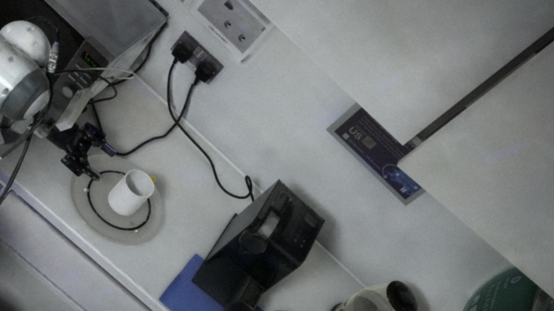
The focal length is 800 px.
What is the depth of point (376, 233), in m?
2.37
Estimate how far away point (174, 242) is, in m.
2.13
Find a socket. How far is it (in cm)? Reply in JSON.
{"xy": [216, 66], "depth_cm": 223.7}
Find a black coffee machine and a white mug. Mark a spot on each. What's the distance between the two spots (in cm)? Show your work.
Black coffee machine: at (260, 239), depth ≈ 199.7 cm
White mug: at (134, 184), depth ≈ 207.5 cm
Gap in the image plane ≈ 35.7 cm
Depth gap = 207.5 − 199.7 = 7.8 cm
Distance = √(gap in the image plane² + depth gap²) = √(35.7² + 7.8²) = 36.5 cm
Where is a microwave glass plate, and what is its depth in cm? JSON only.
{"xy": [78, 184], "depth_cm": 202.1}
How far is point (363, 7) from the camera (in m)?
1.67
